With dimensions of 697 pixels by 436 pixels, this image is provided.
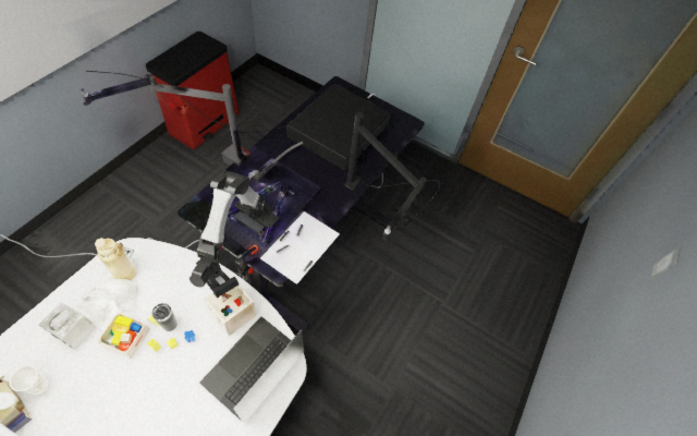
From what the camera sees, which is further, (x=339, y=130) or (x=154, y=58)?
(x=154, y=58)

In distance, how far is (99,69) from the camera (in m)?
2.623

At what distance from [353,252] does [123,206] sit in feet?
5.033

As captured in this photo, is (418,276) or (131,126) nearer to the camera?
(418,276)

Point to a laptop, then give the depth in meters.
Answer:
(276, 355), 1.805 meters

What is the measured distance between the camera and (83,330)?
5.761 ft

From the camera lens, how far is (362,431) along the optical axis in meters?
2.331

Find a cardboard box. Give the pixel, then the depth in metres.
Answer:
(13, 416), 1.550 metres

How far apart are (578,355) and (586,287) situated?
515 mm

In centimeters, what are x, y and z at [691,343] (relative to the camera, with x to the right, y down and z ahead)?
(98.3, 36.1, 129.9)

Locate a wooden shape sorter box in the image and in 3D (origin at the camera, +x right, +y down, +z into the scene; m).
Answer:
(246, 313), at (-0.409, 0.383, 1.818)

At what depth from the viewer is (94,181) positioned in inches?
118.65

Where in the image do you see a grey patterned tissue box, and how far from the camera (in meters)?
[62, 314], 1.708 meters

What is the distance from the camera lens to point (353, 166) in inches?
80.52

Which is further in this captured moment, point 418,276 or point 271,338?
point 418,276

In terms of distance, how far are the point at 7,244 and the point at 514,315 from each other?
3082mm

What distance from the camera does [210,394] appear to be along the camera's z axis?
5.644ft

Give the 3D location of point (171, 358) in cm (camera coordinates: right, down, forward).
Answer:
(-69.7, 55.1, 178.2)

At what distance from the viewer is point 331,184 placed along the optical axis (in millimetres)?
2137

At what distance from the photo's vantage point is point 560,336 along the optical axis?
2.413 metres

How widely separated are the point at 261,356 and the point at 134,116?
6.728 feet

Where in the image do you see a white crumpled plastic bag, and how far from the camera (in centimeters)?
[113,289], 185.7 centimeters
